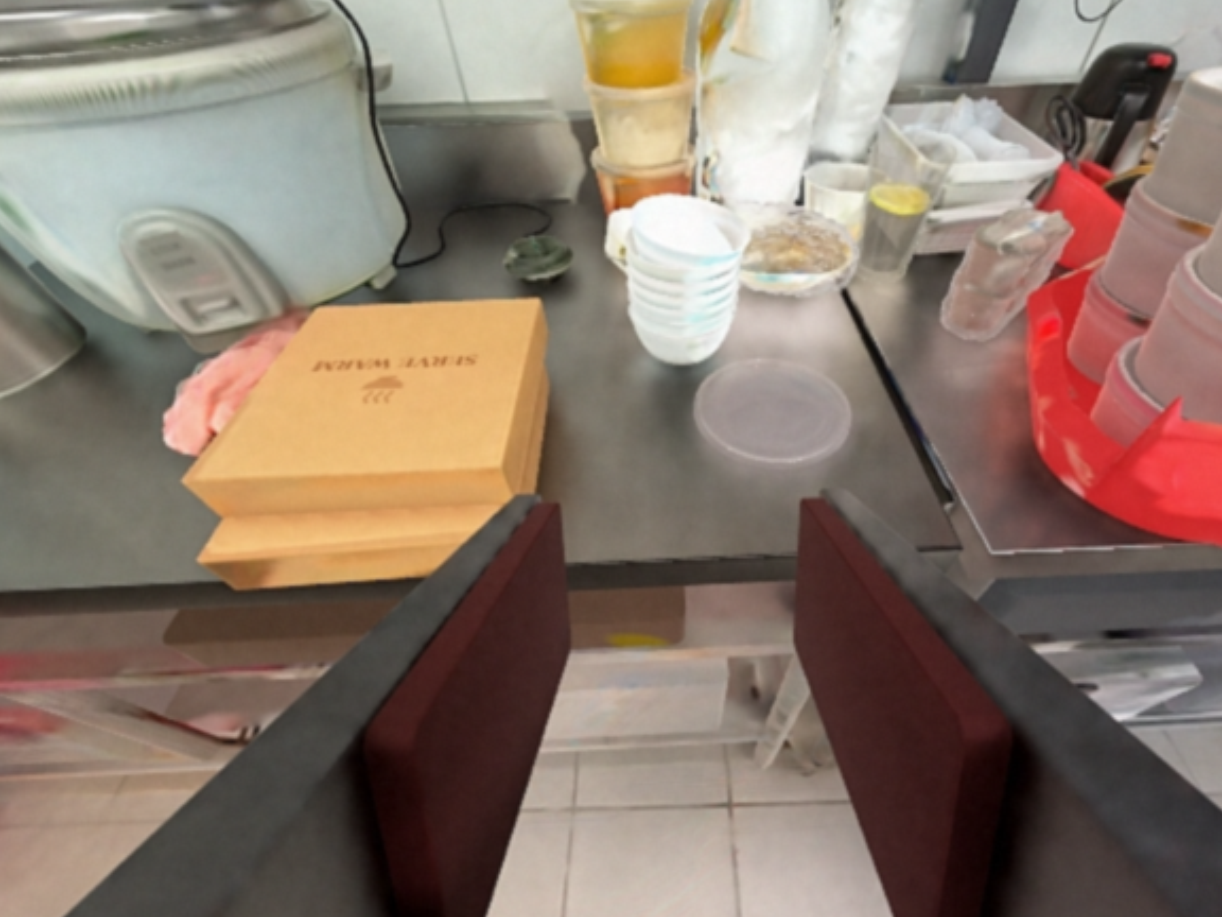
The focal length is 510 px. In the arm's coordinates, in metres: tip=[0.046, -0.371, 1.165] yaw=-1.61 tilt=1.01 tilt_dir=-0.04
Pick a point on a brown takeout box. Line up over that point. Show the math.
Brown takeout box: at (387, 423)
Spot straight below the gripper: (683, 894)
Error right in the picture ≈ -0.206 m
Error up in the picture ≈ 0.226 m
Picture right, in the arm's axes = (cos(yaw), sin(yaw)) = (cos(-1.61), sin(-1.61)) = (-0.039, -0.999)
Picture up, in the arm's axes = (-sin(yaw), cos(yaw)) = (0.999, -0.039)
Move = error right × picture right + error up × picture up = -0.206 × (-0.039, -0.999) + 0.226 × (0.999, -0.039) = (0.234, 0.197) m
Goal = tip + move = (0.046, -0.371) + (0.234, 0.197) = (0.280, -0.174) m
Distance to move = √(0.234² + 0.197²) = 0.306 m
Already lined up (within 0.02 m)? 0.306 ≥ 0.02, so no
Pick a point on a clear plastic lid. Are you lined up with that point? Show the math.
Clear plastic lid: at (762, 395)
Spot straight below the gripper: (683, 894)
Error right in the picture ≈ 0.084 m
Error up in the picture ≈ 0.342 m
Picture right, in the arm's axes = (cos(yaw), sin(yaw)) = (cos(-1.61), sin(-1.61)) = (-0.039, -0.999)
Picture up, in the arm's axes = (-sin(yaw), cos(yaw)) = (0.999, -0.039)
Move = error right × picture right + error up × picture up = 0.084 × (-0.039, -0.999) + 0.342 × (0.999, -0.039) = (0.338, -0.097) m
Goal = tip + move = (0.046, -0.371) + (0.338, -0.097) = (0.384, -0.468) m
Distance to move = √(0.338² + (-0.097)²) = 0.352 m
Lined up (within 0.02 m)? 0.352 ≥ 0.02, so no
